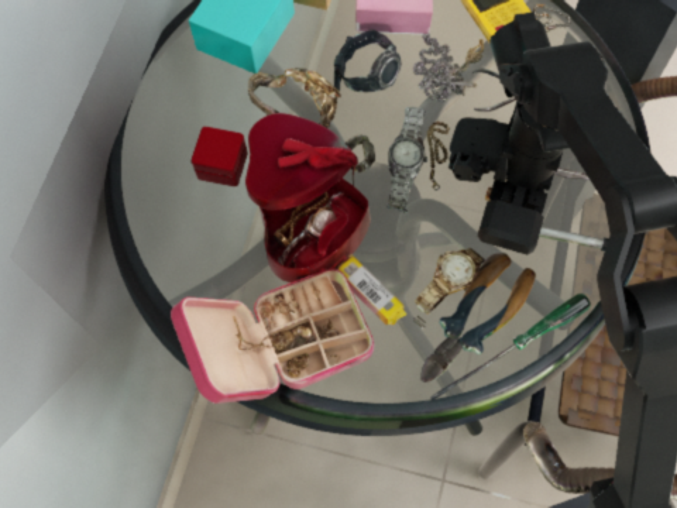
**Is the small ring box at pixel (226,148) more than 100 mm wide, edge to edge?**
no

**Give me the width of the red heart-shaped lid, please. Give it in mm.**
126 mm, roughly.

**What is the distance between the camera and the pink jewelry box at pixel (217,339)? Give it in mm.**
Maybe 869 mm.

